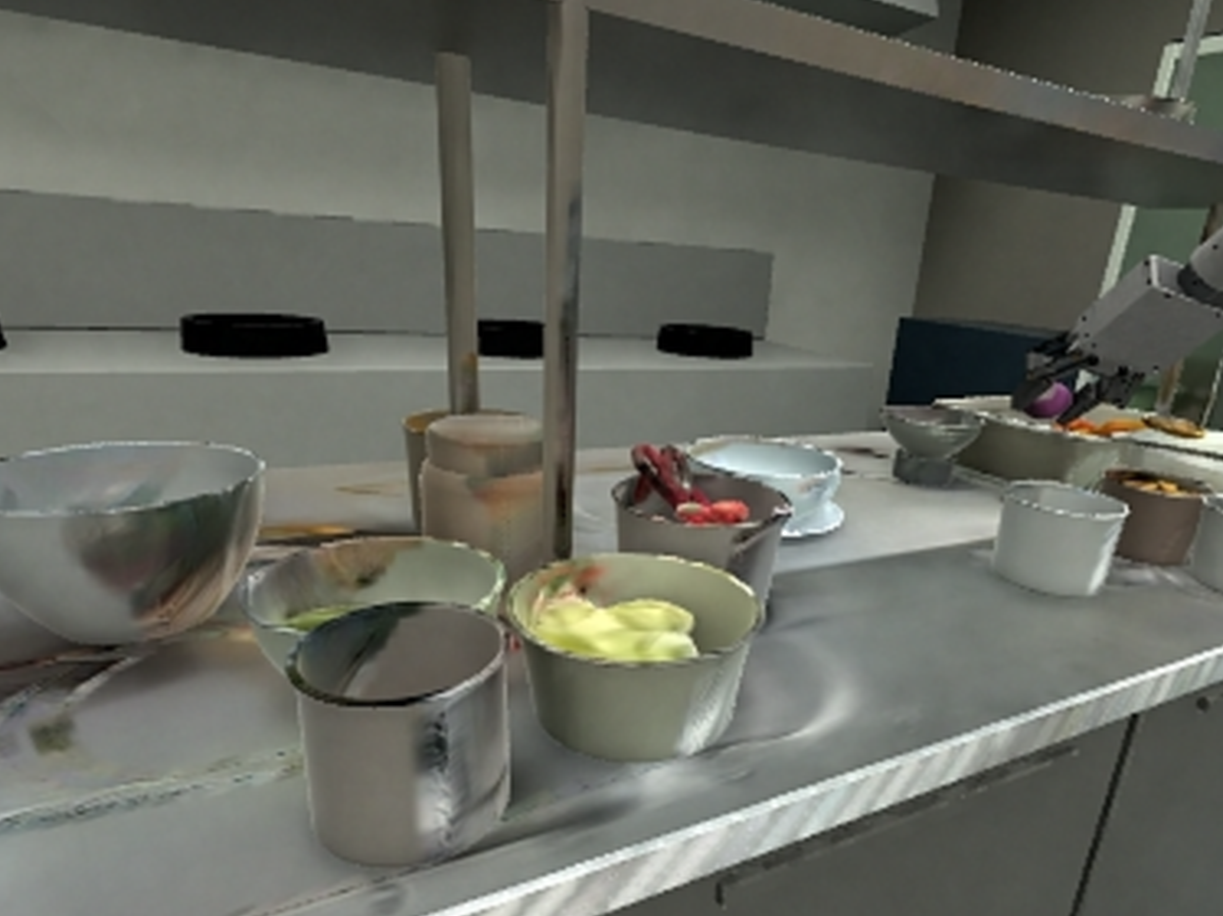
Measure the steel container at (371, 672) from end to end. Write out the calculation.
Actual span ≈ 14.4 cm
Edge pixels: (398, 602), (398, 866)
Span in the image = 866 - 602 = 264 px
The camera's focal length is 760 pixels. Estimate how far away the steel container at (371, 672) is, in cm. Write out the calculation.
Depth = focal length · actual span / span in the image = 760 · 14.4 / 264 = 41.5 cm
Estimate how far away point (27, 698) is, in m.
0.50
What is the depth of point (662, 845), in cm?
42.3
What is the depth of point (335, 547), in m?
0.58
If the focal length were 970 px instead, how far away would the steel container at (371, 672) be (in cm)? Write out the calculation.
Depth = focal length · actual span / span in the image = 970 · 14.4 / 264 = 52.9 cm
